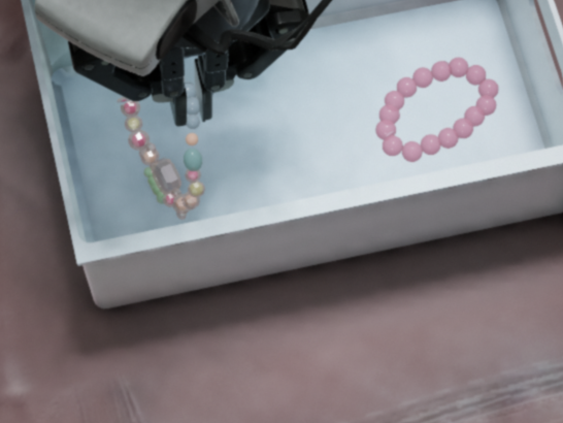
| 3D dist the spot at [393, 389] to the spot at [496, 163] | 14.0 centimeters |
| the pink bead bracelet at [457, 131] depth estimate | 122.2 centimeters |
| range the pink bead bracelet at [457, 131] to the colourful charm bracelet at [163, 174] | 17.6 centimeters |
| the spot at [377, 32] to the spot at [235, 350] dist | 22.9 centimeters |
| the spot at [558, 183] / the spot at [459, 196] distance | 6.0 centimeters |
